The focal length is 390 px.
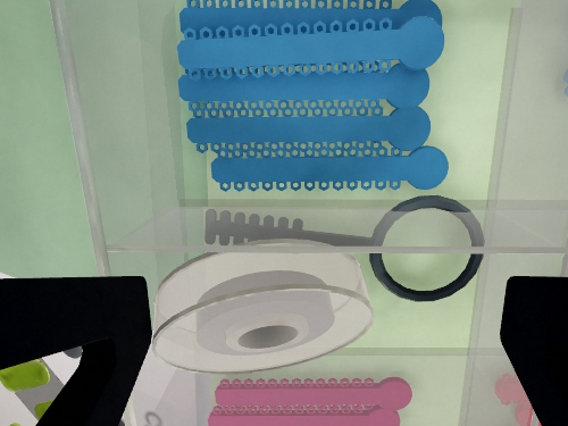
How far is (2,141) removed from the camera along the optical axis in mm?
132

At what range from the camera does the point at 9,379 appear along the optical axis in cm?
16.8

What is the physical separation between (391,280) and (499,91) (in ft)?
0.179

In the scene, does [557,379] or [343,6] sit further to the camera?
[343,6]

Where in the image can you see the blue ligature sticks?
(281,50)

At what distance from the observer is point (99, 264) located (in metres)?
0.074

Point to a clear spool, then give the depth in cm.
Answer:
(191, 310), 7.2 cm

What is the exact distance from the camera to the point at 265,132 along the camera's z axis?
3.81 inches

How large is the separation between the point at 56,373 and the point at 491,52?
0.596 ft

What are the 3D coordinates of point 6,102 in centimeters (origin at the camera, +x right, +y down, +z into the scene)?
(-8.5, -3.4, 12.7)

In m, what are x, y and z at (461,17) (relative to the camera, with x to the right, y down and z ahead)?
(0.042, -0.046, 0.090)

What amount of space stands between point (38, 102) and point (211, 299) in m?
0.092

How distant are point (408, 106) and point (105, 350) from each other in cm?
8.1

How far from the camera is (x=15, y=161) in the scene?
13.2 cm

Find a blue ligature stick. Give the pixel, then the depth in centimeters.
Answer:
(412, 131), 9.4 centimeters

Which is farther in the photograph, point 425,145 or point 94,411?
point 425,145

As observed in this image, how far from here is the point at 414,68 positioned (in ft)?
0.288

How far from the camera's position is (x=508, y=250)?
0.070 meters

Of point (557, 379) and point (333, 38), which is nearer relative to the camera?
point (557, 379)

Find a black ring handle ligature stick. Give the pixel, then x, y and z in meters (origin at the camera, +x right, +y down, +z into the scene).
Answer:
(392, 286), at (0.030, 0.020, 0.104)

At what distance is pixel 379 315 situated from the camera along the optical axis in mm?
112
